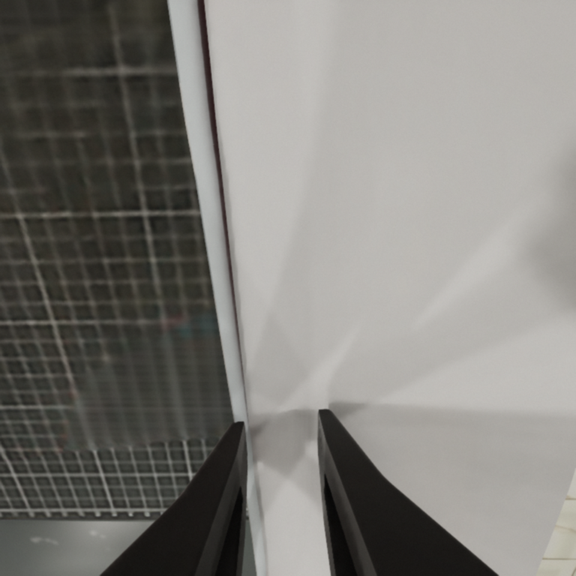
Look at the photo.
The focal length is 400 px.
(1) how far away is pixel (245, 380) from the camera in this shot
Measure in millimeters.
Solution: 100
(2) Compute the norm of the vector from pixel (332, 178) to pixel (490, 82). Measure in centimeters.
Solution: 3.1
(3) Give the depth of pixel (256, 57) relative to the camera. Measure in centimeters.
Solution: 7.0
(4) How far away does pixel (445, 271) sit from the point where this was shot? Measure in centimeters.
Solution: 8.4
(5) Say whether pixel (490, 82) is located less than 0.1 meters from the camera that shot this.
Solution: yes
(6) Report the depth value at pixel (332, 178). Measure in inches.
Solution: 3.1
